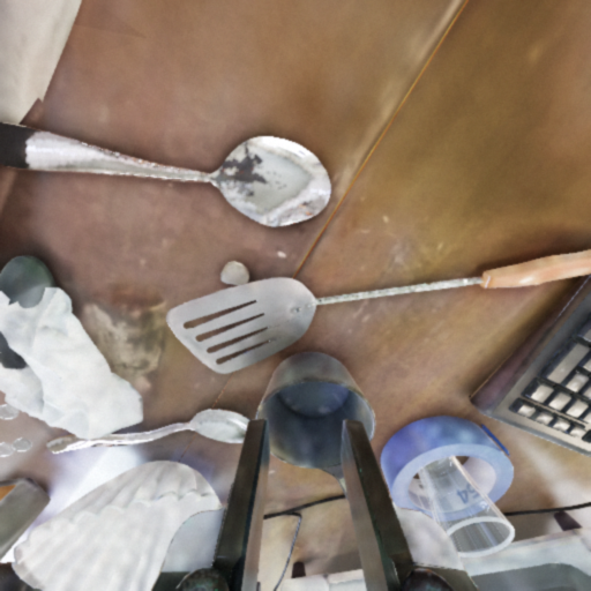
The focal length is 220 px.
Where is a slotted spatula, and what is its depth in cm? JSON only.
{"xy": [292, 306], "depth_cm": 15.5}
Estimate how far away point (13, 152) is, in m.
0.13
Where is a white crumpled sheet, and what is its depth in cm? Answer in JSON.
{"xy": [69, 379], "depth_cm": 14.9}
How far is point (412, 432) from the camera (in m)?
0.20
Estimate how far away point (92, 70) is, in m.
0.12
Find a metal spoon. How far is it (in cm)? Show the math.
Position in the image: (263, 182)
Edge pixels: (12, 167), (329, 184)
Span in pixels = √((329 - 12)² + (184 - 167)²) = 317 px
True span ≈ 18.8 cm
Depth = focal length × true span / span in pixels = 220 × 18.8 / 317 = 13.0 cm
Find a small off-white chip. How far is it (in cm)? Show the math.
Position in the image: (230, 276)
Edge pixels: (231, 283), (241, 263)
Span in pixels = √((241 - 231)² + (283 - 263)²) = 22 px
True span ≈ 1.6 cm
Depth = focal length × true span / span in pixels = 220 × 1.6 / 22 = 16.0 cm
